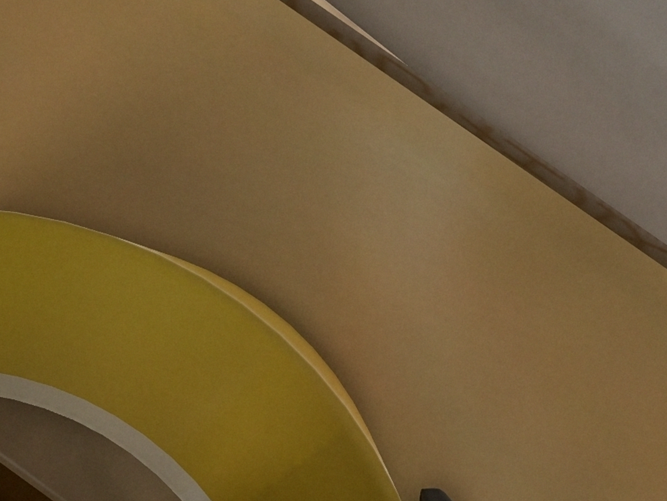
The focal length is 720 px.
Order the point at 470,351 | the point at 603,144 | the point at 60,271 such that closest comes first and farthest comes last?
the point at 60,271, the point at 470,351, the point at 603,144

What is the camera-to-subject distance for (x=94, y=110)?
13.0 centimetres

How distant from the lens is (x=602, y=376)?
0.418 feet

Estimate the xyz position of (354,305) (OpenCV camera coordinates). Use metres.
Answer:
(0.004, 0.010, 0.128)

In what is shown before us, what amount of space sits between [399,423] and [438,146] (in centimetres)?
5.0

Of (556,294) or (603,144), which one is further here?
(603,144)

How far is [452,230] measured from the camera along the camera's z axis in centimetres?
12.9

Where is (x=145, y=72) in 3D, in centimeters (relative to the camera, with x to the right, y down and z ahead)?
(-3.4, -3.2, 13.1)

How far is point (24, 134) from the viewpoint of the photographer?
0.129m

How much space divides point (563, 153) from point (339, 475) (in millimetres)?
283

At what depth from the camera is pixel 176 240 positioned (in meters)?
0.128

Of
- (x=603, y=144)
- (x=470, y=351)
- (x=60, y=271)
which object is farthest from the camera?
(x=603, y=144)

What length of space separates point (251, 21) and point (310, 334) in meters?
0.058

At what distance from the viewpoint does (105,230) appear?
128 mm

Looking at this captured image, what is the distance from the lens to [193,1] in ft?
0.433

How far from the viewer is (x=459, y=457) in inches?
4.94

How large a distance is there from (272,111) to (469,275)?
0.046 m

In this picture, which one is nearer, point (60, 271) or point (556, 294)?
point (60, 271)

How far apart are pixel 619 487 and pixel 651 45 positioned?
0.150 meters

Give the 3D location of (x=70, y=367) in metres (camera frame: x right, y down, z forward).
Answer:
(-0.030, 0.013, 0.083)

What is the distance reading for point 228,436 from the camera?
0.271 feet

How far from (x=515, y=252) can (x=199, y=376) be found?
0.068m

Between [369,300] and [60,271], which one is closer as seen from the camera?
[60,271]
